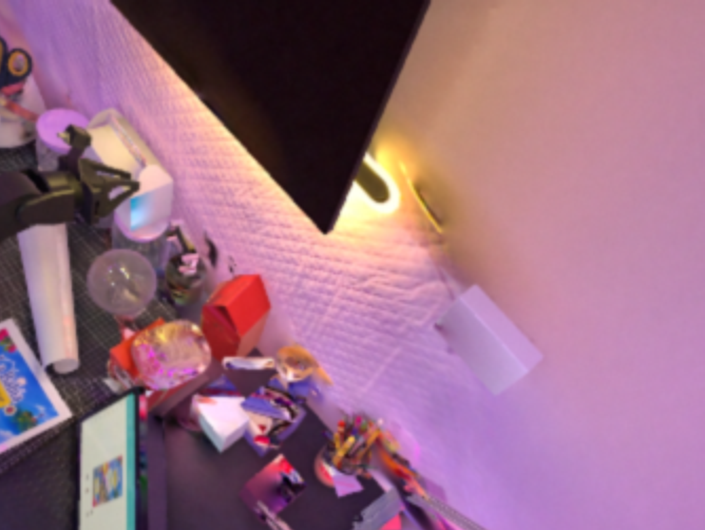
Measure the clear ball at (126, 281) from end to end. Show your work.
Physical size ≈ 11.3 cm
Edge pixels: (87, 281), (155, 281)
Apparent size = 155 - 87 = 68 px
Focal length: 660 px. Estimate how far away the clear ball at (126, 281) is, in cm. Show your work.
Distance = focal length * physical size / apparent size = 660 * 11.3 / 68 = 109.7 cm
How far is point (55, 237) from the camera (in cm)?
118.5
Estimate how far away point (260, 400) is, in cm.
111.3
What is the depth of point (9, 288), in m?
1.172
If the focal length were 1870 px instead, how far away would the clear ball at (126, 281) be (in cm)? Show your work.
Distance = focal length * physical size / apparent size = 1870 * 11.3 / 68 = 310.8 cm
